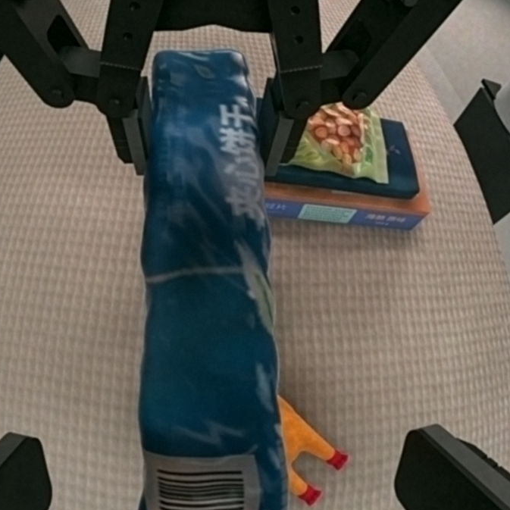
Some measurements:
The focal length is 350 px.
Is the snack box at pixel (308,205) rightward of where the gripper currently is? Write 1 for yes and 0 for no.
1

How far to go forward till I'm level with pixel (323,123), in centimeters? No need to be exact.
Around 17 cm.

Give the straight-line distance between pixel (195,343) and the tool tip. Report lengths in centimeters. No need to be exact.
Around 4 cm.

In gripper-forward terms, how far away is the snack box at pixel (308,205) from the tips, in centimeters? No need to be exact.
Around 20 cm.

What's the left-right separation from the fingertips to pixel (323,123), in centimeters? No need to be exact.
8 cm to the right.

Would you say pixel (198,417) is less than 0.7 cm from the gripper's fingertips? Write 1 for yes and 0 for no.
0

